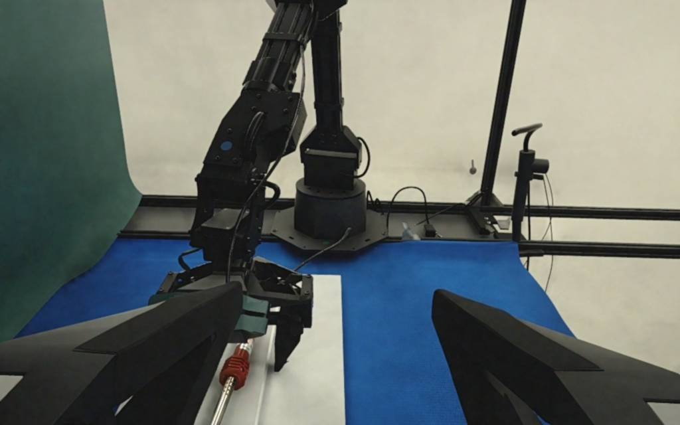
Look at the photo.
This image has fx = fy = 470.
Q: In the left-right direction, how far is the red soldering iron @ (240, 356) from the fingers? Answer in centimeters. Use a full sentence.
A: The left-right offset of the red soldering iron @ (240, 356) with respect to the end effector is 10.3 cm left.
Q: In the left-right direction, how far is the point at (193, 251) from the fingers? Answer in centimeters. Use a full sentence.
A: The left-right offset of the point at (193, 251) with respect to the end effector is 13.8 cm left.
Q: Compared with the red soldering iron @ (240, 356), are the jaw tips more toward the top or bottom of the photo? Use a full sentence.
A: The jaw tips are closer to the top edge than the red soldering iron @ (240, 356).
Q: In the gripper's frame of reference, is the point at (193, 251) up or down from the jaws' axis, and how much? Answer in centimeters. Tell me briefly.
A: It's 12.2 cm down in the gripper's frame.
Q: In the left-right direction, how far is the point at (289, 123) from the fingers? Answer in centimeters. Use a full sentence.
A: The left-right offset of the point at (289, 123) with respect to the end effector is 5.0 cm left.
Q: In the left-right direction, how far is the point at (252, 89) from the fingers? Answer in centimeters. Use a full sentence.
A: The left-right offset of the point at (252, 89) with respect to the end effector is 8.9 cm left.
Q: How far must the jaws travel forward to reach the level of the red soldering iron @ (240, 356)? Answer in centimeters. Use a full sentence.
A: In the gripper's forward direction, the gap from the tips to the red soldering iron @ (240, 356) measures 23.2 cm.
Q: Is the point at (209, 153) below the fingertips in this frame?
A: No.
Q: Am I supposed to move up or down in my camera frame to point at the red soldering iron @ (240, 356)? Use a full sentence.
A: For the fingers to point right at the red soldering iron @ (240, 356), the wrist-cam view says move down.
